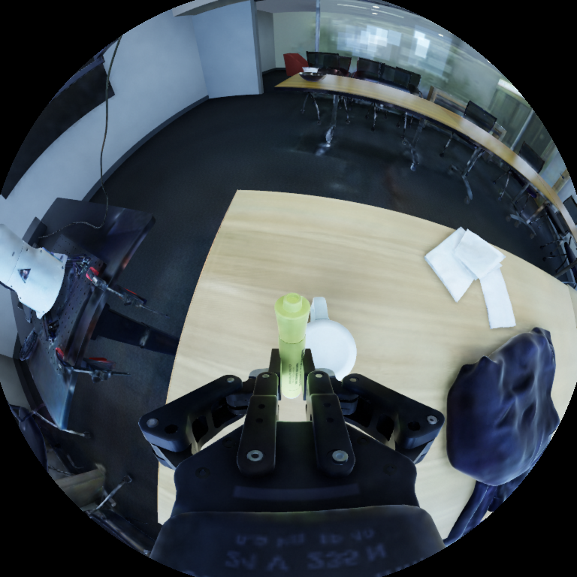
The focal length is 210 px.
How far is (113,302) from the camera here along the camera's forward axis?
1129 mm

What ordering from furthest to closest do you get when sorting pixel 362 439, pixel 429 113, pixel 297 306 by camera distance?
pixel 429 113 > pixel 297 306 > pixel 362 439

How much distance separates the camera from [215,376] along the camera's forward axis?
289 millimetres

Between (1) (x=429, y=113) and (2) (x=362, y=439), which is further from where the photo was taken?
(1) (x=429, y=113)

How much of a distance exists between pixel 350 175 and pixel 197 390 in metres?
1.868

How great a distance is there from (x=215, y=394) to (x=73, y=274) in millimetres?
593

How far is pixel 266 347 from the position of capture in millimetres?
307

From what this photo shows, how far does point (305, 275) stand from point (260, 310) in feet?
0.317

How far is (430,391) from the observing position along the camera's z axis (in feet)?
0.870

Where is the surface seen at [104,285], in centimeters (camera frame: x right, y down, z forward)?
(-36.2, -0.5, 30.0)

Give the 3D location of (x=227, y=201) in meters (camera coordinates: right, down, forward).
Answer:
(-0.461, -0.654, 1.437)

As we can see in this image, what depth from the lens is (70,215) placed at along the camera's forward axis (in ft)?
1.583

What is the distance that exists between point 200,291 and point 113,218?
0.403 m

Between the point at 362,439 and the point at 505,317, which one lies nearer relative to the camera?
the point at 362,439

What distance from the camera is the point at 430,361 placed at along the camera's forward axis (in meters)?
0.286

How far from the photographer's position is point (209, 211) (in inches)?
55.26

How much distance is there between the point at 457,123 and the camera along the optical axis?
826mm

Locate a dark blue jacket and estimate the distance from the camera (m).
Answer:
(498, 387), 0.196 m

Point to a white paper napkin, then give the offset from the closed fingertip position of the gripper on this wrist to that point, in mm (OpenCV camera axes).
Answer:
(494, 291), offset (490, -48, 173)
